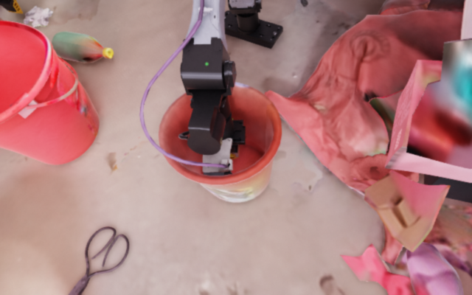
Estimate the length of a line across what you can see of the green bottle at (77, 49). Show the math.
True span ≈ 8.5 cm
Edges: (75, 61), (80, 33)
Apparent span = √((80 - 75)² + (61 - 33)²) = 28 px
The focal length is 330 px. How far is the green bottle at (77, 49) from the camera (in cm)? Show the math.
Distance from the camera = focal length × true span / apparent span = 330 × 8.5 / 28 = 100.2 cm
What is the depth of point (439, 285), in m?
0.584
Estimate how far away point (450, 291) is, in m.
0.578
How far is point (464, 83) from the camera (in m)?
0.391
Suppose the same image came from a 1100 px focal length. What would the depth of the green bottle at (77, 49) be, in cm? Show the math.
Distance from the camera = focal length × true span / apparent span = 1100 × 8.5 / 28 = 333.9 cm
